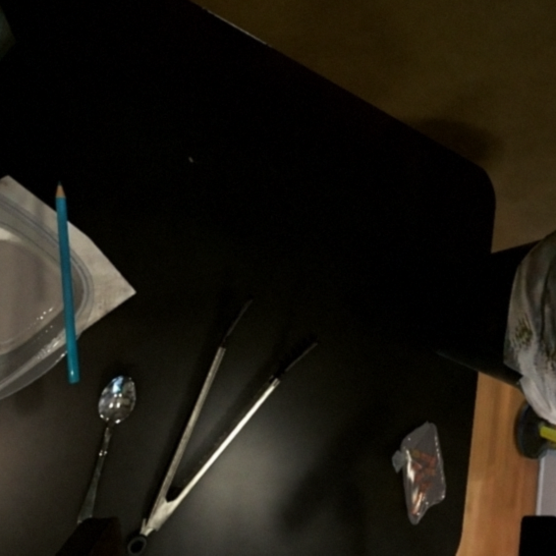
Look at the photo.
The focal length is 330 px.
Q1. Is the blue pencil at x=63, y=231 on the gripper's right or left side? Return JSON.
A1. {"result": "left"}

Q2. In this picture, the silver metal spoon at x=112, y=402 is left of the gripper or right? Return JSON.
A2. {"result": "left"}

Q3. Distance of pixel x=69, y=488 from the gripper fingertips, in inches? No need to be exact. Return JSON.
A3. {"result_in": 16}

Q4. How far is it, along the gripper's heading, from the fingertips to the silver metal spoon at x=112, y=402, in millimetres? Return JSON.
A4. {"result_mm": 282}

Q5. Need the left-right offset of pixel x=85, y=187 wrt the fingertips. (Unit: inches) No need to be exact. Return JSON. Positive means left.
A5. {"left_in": 10}

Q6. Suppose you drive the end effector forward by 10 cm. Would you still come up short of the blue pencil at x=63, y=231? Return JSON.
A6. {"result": true}

